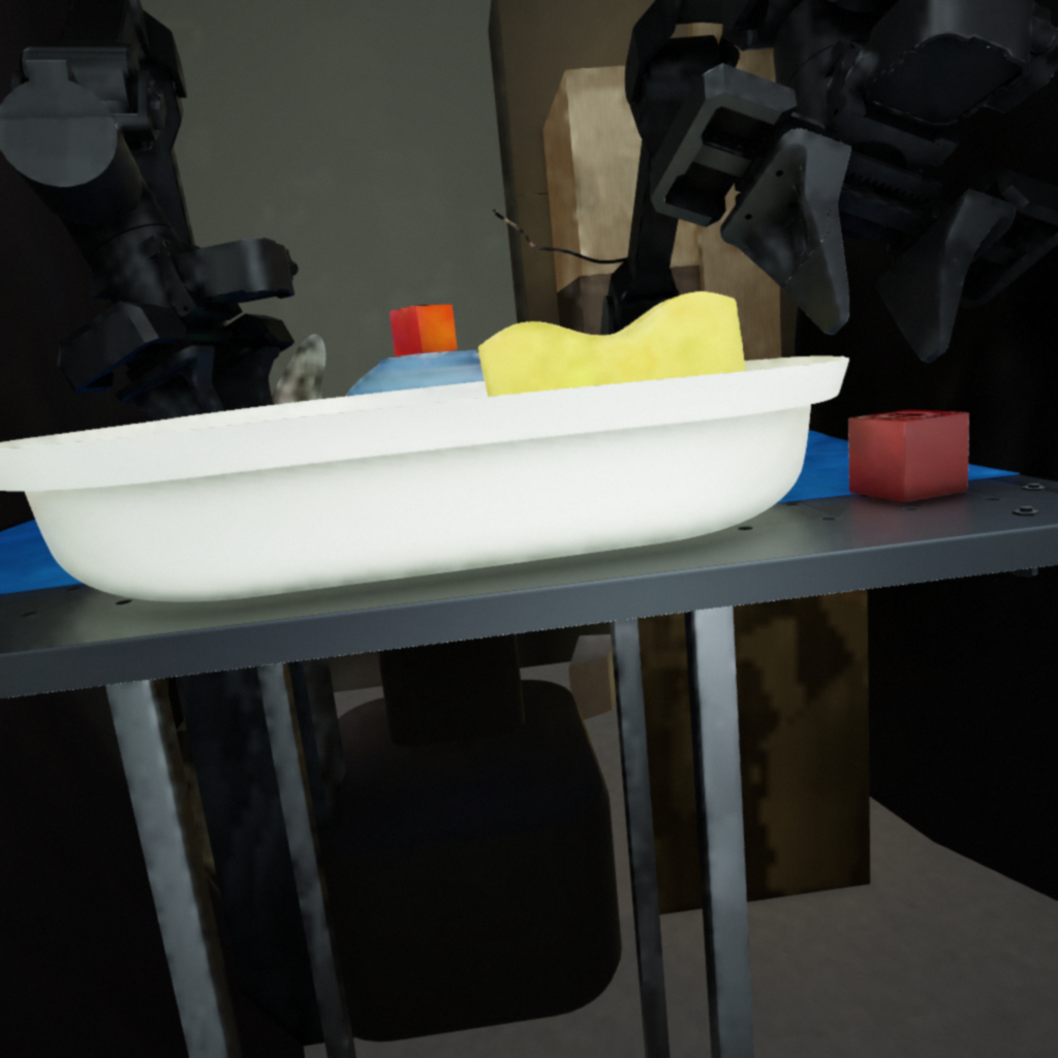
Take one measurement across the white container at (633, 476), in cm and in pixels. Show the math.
Real size ≈ 23.5 cm
Edge pixels: (39, 529), (807, 431)
Size in the image = √((807 − 39)² + (529 − 431)²) = 774 px
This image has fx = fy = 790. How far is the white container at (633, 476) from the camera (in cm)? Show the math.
Depth = focal length × real size / size in the image = 790 × 23.5 / 774 = 24.0 cm
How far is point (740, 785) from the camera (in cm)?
40.6
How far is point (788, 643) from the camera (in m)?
1.089
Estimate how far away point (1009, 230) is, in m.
0.380
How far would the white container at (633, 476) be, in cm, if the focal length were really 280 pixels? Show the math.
Depth = focal length × real size / size in the image = 280 × 23.5 / 774 = 8.5 cm
